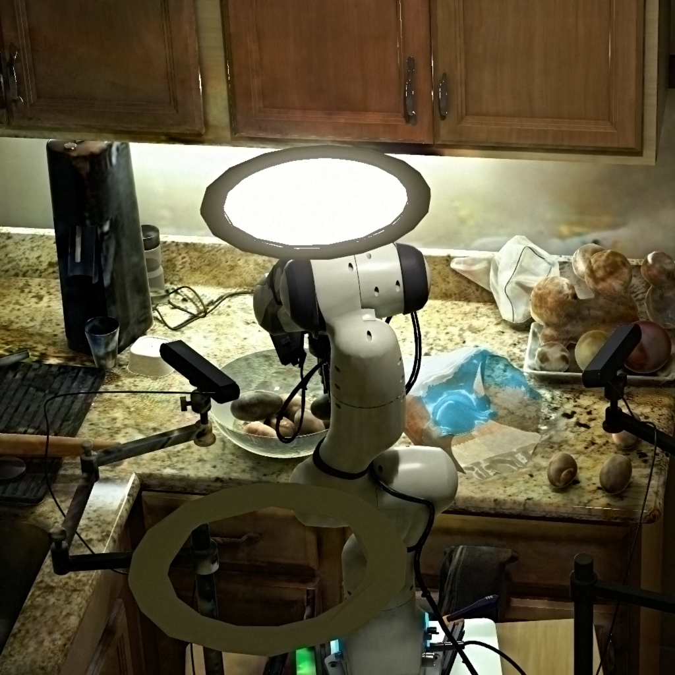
[INFO] the spot at pixel 325,480 range from camera: 3.73 m
[INFO] the spot at pixel 58,307 z distance from camera: 4.89 m
[INFO] the spot at pixel 122,287 observed depth: 4.70 m
[INFO] the spot at pixel 47,520 depth value: 4.31 m
[INFO] dist the spot at pixel 47,520 to the spot at pixel 648,394: 1.10 m
[INFO] the spot at pixel 525,64 camera depth: 4.21 m
[INFO] camera range to the spot at pixel 648,394: 4.54 m
